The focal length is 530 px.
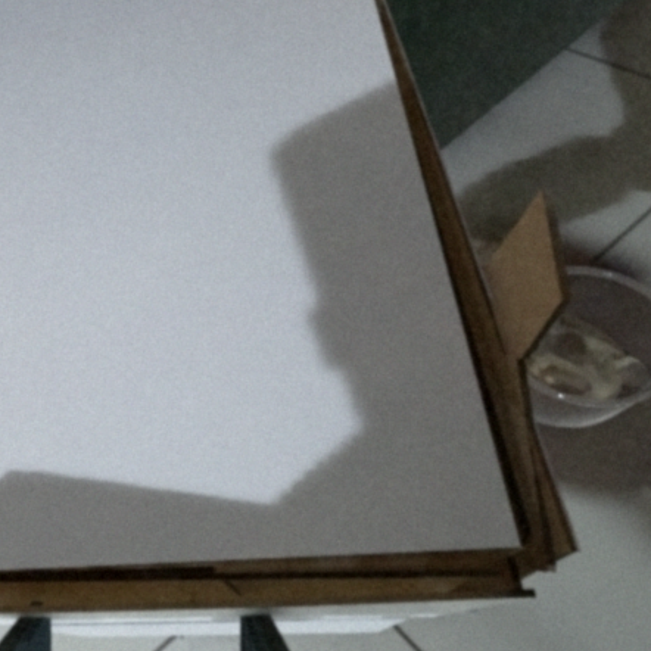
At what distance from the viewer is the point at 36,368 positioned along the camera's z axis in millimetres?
135

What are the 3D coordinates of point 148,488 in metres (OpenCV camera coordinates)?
(-0.044, 0.040, 0.117)

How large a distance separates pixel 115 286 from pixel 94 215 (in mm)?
33

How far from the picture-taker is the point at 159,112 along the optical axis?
0.199 metres

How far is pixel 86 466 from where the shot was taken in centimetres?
11.9

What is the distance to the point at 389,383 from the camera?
0.446 feet

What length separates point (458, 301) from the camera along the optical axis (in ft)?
0.522

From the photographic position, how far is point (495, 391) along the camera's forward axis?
150mm

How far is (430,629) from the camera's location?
0.401 metres

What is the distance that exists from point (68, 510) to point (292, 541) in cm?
5.5

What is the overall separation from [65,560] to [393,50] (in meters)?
0.209

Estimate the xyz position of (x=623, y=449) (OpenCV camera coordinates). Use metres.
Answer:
(0.216, 0.109, 0.494)

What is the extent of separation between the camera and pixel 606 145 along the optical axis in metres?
0.686

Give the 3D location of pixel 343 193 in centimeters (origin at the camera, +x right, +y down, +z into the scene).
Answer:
(0.0, -3.6, 17.3)

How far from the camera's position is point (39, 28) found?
23.8cm

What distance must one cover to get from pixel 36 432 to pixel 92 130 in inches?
4.91
